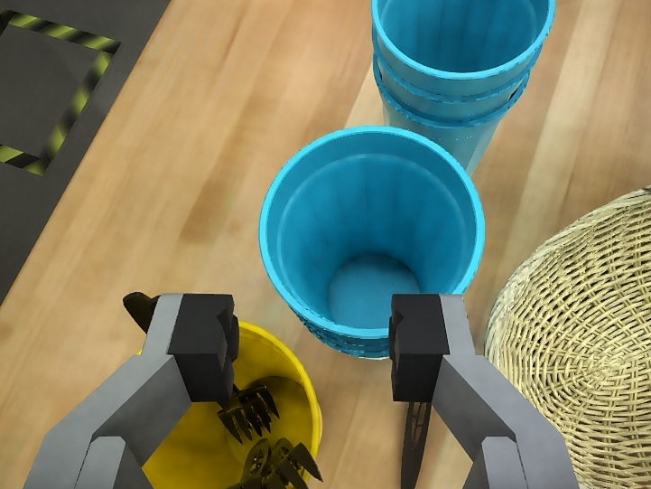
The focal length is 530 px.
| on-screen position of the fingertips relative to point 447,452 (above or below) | above |
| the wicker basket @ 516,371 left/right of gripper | right |
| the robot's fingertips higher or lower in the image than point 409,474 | higher |
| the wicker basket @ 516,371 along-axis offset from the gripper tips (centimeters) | 9.0 |
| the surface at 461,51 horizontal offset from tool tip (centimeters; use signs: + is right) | 7.4 |
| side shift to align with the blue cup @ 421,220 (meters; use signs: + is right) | 0.042 |
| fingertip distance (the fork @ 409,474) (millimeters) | 226 |
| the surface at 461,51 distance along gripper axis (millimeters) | 212 |
